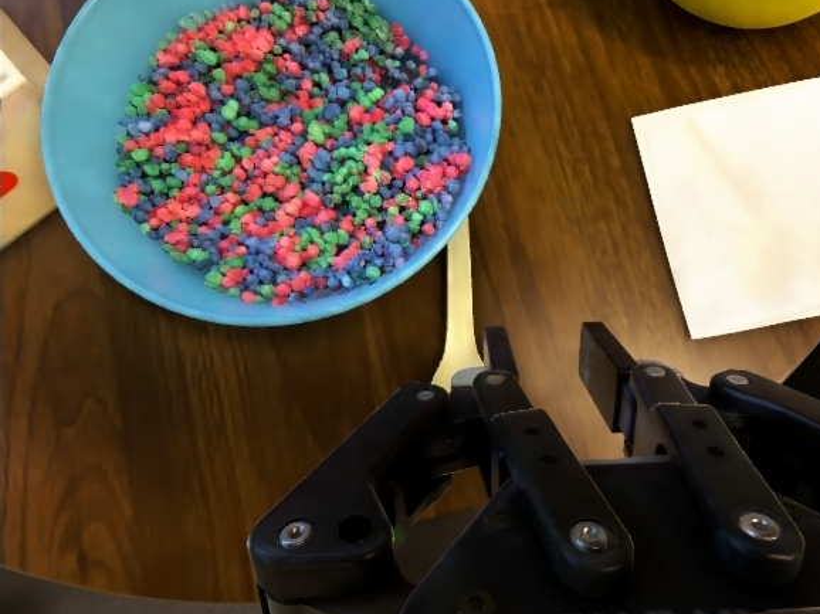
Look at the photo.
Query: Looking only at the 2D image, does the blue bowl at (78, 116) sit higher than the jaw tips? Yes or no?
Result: Yes.
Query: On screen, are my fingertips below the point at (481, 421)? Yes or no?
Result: No.
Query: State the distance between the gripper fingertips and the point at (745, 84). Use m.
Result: The point at (745, 84) is 0.208 meters away.
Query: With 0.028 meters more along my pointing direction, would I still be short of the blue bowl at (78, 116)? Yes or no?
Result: Yes.
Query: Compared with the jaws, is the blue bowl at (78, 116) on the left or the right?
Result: It's left for the blue bowl at (78, 116).
